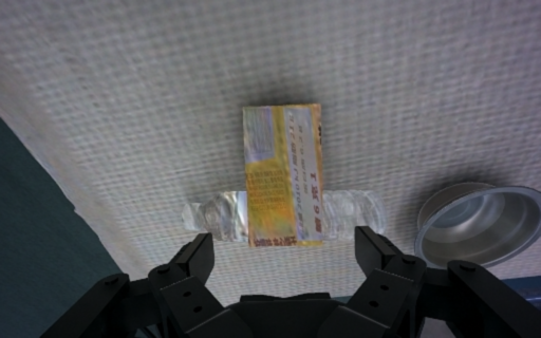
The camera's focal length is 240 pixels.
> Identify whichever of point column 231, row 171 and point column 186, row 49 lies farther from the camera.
Point column 231, row 171
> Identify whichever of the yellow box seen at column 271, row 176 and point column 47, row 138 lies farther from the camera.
Point column 47, row 138
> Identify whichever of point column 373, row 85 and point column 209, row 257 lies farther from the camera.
Point column 373, row 85
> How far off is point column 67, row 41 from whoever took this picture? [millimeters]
206 mm
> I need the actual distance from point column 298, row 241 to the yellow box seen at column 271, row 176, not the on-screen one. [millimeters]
66 mm
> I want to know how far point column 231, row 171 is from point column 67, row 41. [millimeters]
187 mm
